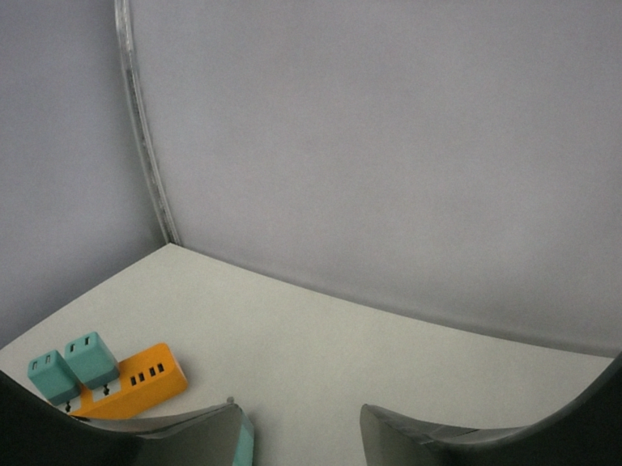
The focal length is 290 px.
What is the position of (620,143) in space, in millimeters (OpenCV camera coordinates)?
(258, -75, 138)

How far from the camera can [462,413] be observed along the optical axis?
0.182 m

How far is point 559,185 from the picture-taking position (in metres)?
0.190

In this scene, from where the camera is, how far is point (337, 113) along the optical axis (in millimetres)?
288

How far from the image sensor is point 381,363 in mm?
248

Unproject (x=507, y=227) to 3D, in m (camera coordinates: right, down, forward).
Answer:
(0.186, -0.005, 0.236)

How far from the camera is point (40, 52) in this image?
0.290 metres

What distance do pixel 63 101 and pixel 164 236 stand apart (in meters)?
0.360

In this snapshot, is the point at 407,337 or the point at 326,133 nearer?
the point at 407,337

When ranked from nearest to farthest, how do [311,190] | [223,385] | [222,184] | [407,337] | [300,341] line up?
[223,385] → [407,337] → [300,341] → [311,190] → [222,184]

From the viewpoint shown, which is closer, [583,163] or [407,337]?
[583,163]

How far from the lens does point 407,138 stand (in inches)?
10.20

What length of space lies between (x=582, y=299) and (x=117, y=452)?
360 mm

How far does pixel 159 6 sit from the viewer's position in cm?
35.4

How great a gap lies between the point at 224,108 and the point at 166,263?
298 millimetres

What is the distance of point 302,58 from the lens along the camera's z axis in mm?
279

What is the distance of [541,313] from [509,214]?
0.124 metres
